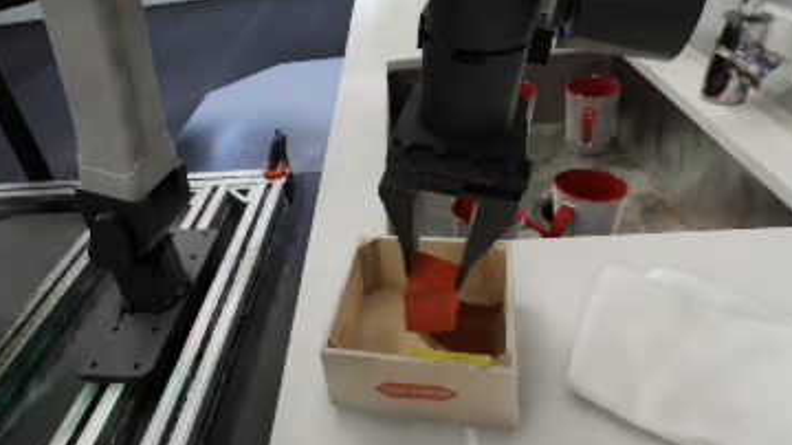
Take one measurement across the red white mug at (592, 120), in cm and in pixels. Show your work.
Actual size: about 13.7 cm
Edge pixels: (592, 74), (592, 149)
Size in the image = 149 - 74 = 75 px
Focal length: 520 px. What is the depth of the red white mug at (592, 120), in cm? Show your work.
Depth = focal length * actual size / size in the image = 520 * 13.7 / 75 = 95.0 cm
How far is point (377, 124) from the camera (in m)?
0.78
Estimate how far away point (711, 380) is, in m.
0.35
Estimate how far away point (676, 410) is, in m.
0.34
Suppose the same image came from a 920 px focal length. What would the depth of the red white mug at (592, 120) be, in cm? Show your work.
Depth = focal length * actual size / size in the image = 920 * 13.7 / 75 = 168.1 cm
